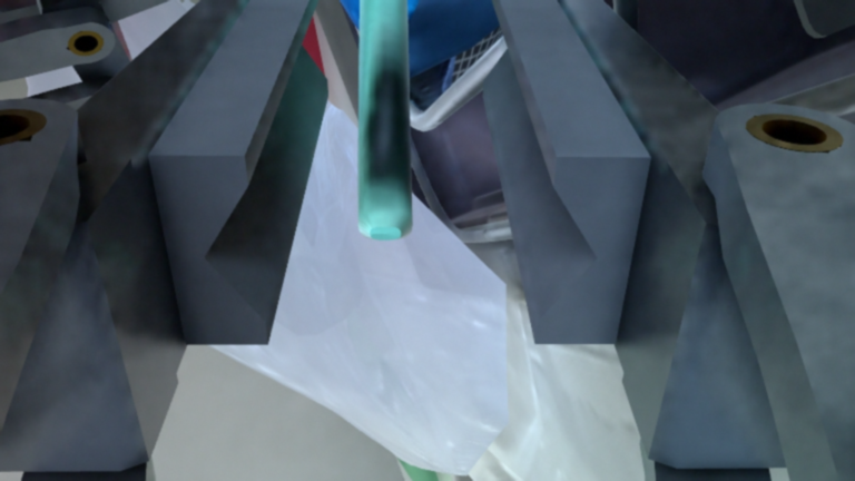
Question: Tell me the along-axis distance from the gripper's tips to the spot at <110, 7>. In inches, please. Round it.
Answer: About 1in, forward only.

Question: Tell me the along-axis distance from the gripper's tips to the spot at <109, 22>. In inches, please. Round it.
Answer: About 1in, forward only.

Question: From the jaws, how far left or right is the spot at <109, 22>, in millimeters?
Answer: Roughly 55mm to the left for the spot at <109, 22>.

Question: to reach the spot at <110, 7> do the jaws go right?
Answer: no

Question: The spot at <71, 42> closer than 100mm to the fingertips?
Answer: yes

